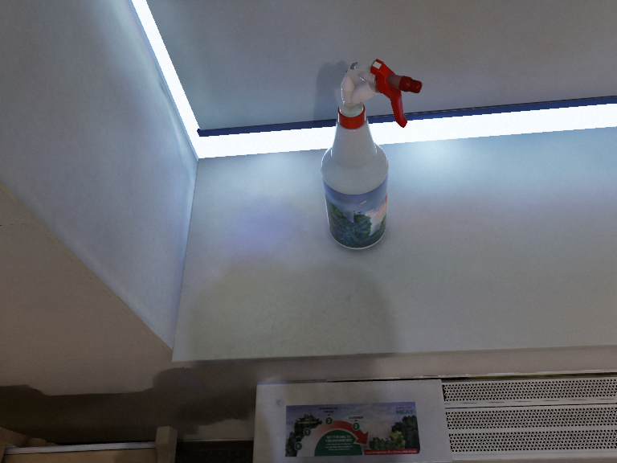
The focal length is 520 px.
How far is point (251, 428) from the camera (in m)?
1.181
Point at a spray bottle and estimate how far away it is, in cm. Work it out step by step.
Location: (355, 205)
Endpoints: (322, 184), (387, 180)
Apparent size = √((387 − 322)² + (184 − 180)²) = 65 px
Real size ≈ 8.3 cm
Distance from the camera = focal length × real size ÷ apparent size = 520 × 8.3 ÷ 65 = 66.4 cm
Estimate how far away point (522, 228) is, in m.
0.756
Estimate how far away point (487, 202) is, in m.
0.786
